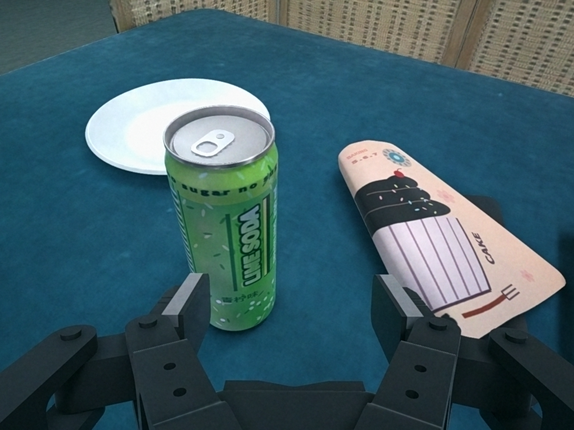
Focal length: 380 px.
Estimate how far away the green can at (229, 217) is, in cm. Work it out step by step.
Physical span ≈ 5.3 cm
Edge pixels: (178, 221), (277, 214)
Span in the image = √((277 - 178)² + (221 - 214)²) = 99 px
Depth = focal length × physical span / span in the image = 380 × 5.3 / 99 = 20.3 cm
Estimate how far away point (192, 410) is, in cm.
6.7
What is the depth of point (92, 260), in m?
0.31
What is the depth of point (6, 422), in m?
0.07
